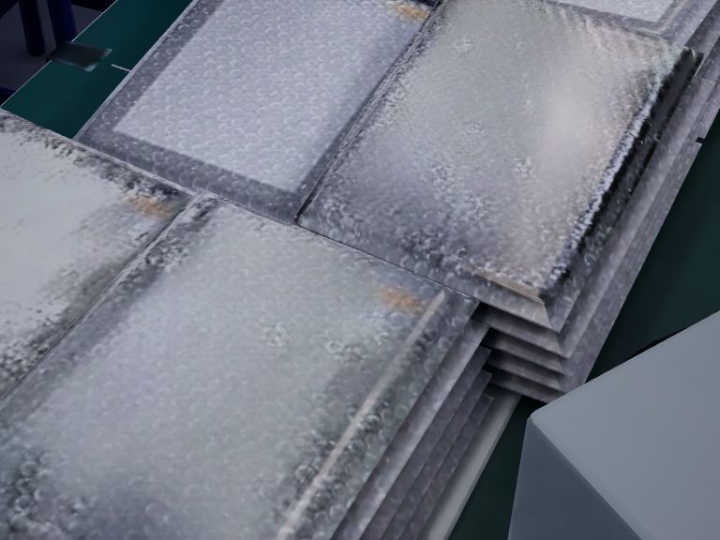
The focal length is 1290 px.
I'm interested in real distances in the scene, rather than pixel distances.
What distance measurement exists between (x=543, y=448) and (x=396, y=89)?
39.8 cm

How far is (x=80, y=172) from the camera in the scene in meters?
0.820

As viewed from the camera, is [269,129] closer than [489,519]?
No

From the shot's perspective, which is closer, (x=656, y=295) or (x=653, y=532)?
(x=653, y=532)

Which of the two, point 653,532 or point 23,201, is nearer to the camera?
point 653,532

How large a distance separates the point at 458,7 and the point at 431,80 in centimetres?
8.0

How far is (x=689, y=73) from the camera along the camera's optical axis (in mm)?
861

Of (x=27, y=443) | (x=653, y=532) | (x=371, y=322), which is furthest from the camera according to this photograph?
(x=371, y=322)

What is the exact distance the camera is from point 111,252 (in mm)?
769

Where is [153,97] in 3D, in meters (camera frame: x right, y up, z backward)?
(-0.144, 0.120, -0.899)

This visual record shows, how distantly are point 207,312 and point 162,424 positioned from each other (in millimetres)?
80

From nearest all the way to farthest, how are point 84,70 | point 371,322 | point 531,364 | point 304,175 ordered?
point 371,322 < point 531,364 < point 304,175 < point 84,70

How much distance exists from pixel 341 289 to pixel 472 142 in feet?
0.480

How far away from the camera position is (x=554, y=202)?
0.767 meters

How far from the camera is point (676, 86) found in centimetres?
84.9

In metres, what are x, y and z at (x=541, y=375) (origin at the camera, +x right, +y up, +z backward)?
(0.105, -0.061, -0.750)

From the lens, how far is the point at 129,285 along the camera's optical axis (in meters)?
0.731

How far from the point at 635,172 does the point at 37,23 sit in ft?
5.361

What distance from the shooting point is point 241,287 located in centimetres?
72.8

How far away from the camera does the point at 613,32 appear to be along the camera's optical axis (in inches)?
34.67

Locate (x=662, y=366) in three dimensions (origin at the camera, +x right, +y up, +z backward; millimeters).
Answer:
(121, -38, -515)

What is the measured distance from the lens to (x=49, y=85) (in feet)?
3.260

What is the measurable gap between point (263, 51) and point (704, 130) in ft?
1.063
